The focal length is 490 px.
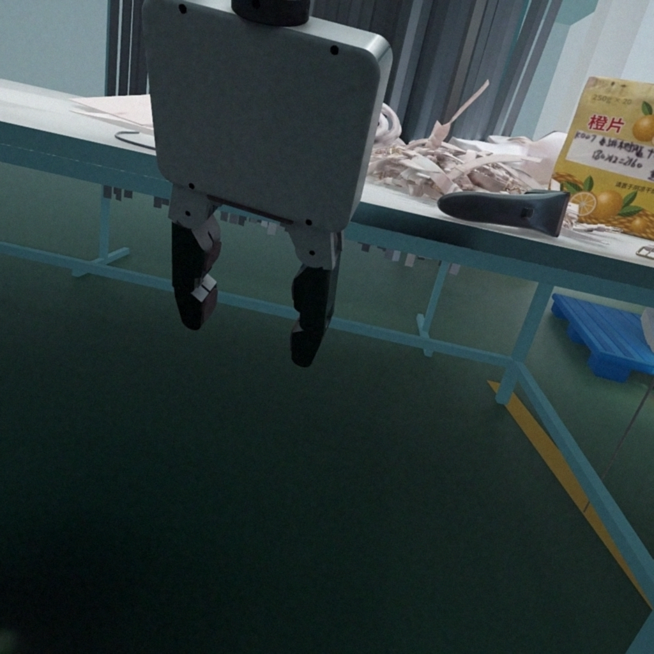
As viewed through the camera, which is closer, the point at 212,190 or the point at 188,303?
the point at 212,190

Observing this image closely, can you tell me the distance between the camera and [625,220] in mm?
934

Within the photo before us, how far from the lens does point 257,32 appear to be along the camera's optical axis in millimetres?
291

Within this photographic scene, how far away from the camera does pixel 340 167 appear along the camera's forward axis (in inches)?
13.08

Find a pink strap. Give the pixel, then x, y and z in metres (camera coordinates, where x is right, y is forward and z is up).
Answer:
(483, 161), at (0.243, 0.767, 0.258)

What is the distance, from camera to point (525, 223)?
59.6 cm

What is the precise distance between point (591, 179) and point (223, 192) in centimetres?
84.5

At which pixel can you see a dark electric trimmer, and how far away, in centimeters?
[542,209], 59.7 centimeters

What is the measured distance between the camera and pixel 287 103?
0.314 m

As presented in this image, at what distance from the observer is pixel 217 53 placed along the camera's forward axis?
30.6 centimetres

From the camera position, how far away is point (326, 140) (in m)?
0.322

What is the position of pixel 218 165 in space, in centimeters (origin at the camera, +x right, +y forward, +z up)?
(-7.9, 36.0, 11.8)

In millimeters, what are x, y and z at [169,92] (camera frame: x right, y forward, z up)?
(-106, 333, 158)

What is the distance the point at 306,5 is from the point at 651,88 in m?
0.878

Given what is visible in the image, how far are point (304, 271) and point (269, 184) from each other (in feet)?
0.255

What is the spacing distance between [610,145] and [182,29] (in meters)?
0.897

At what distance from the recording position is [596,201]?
953 millimetres

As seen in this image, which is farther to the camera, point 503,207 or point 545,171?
point 545,171

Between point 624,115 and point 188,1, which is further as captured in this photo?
point 624,115

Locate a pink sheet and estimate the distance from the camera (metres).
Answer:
(134, 107), 1.036 metres
